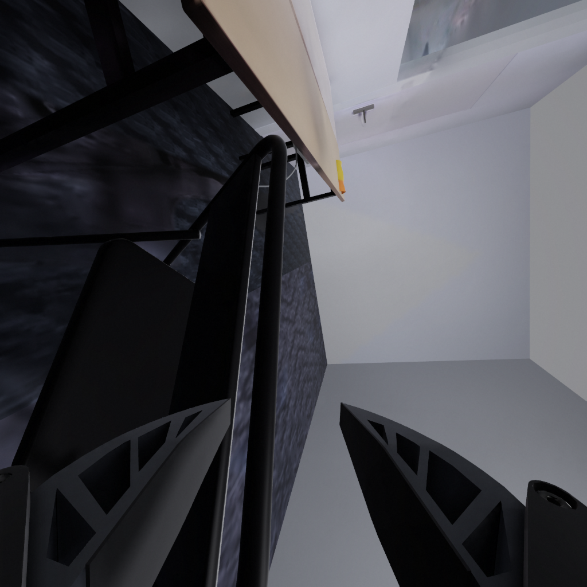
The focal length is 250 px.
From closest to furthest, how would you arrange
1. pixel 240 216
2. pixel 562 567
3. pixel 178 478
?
pixel 562 567, pixel 178 478, pixel 240 216

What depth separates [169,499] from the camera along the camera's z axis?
0.063 metres

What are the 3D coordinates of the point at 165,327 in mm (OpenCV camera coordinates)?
(-257, 69, 503)

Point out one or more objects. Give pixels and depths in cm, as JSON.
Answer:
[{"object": "black seat", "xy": [107, 382], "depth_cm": 38.5}]

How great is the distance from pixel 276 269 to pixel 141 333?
0.371 metres

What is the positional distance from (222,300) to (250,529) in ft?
0.580

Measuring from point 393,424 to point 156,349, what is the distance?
0.494 m

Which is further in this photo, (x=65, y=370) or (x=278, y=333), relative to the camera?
(x=65, y=370)

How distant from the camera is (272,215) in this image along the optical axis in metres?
0.223

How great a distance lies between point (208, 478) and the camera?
0.593ft

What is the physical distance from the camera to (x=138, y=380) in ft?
1.424

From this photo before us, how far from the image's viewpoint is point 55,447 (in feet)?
1.038

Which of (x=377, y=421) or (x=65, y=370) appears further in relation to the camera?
(x=65, y=370)

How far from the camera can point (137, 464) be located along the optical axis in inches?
2.36

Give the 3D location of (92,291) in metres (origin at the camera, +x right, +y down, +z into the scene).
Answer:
(-0.305, -0.003, 0.379)

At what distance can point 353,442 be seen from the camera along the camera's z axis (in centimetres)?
9.1

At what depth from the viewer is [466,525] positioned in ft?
0.158

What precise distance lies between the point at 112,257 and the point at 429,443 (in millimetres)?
492
